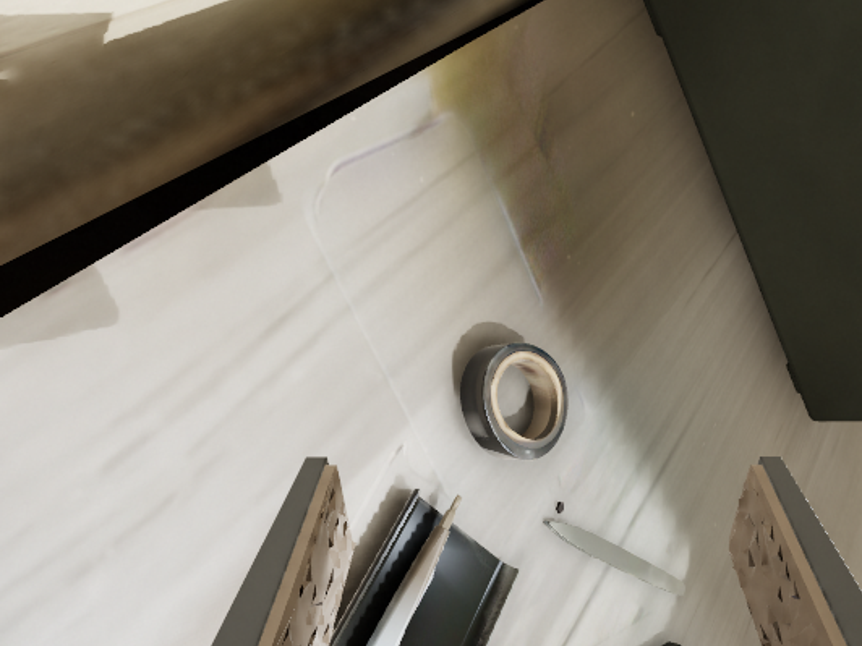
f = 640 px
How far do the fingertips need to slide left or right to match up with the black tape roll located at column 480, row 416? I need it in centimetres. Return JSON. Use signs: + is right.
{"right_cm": -2.0}
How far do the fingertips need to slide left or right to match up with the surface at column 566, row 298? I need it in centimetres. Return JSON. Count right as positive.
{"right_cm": 1.9}
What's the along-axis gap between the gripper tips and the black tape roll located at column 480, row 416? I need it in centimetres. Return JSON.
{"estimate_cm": 11.2}
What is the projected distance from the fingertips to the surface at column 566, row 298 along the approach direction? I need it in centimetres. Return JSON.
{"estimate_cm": 19.3}
